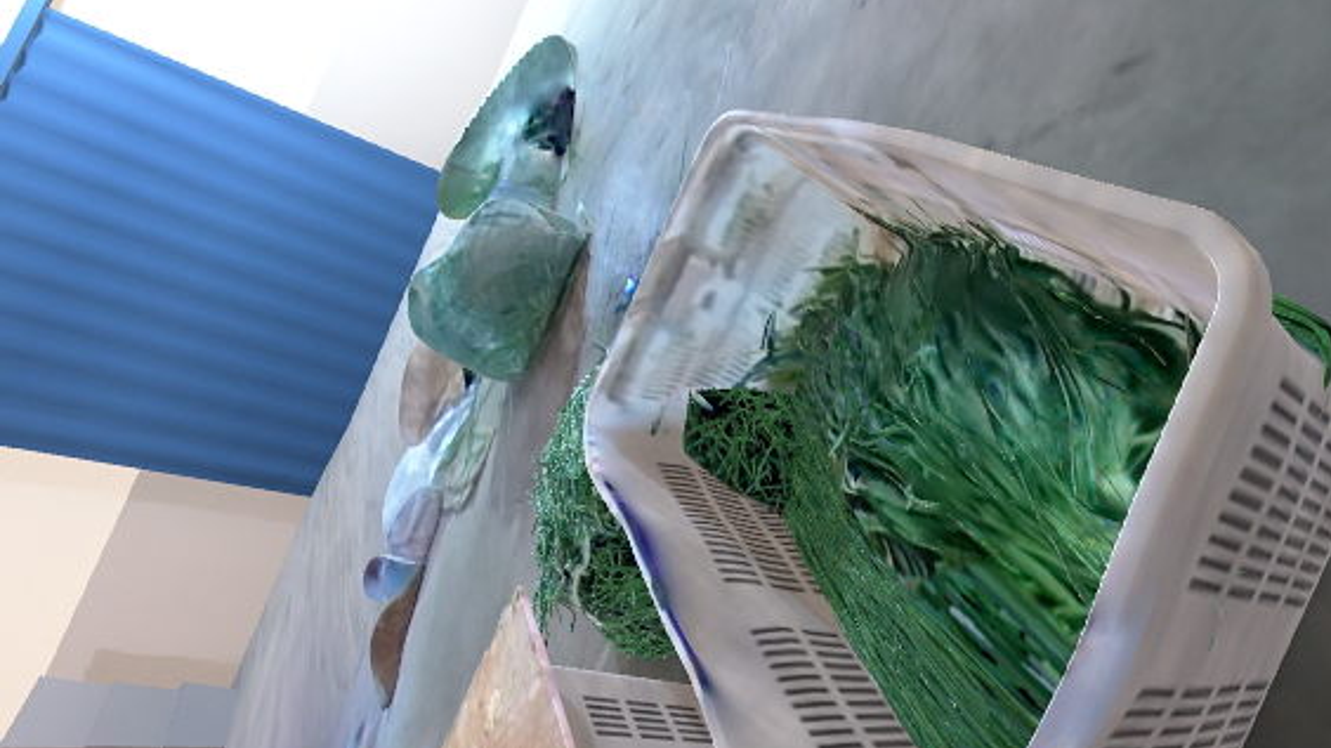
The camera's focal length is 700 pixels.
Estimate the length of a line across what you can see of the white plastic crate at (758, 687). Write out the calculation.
True span ≈ 74.6 cm
Opposite edges: (583, 418), (1304, 612)
Span in the image = √((1304 − 583)² + (612 − 418)²) = 747 px
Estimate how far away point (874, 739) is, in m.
0.575
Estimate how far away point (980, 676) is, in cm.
52.0
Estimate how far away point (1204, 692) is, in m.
0.438
